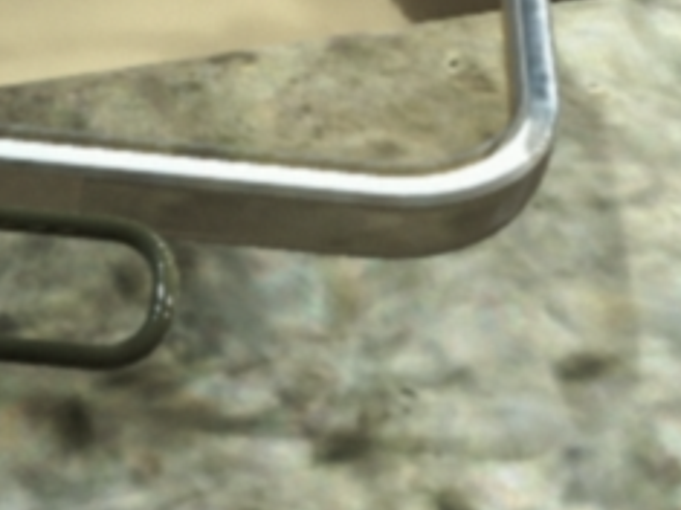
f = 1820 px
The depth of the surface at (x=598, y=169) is 36.0 centimeters.
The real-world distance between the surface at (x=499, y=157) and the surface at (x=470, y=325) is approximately 4.6 centimeters.
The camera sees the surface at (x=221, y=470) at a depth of 29.3 centimeters.
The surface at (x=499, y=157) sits 28.7 centimeters from the camera.
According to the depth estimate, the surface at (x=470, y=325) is 32.4 centimeters from the camera.
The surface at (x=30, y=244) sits 32.5 centimeters from the camera.
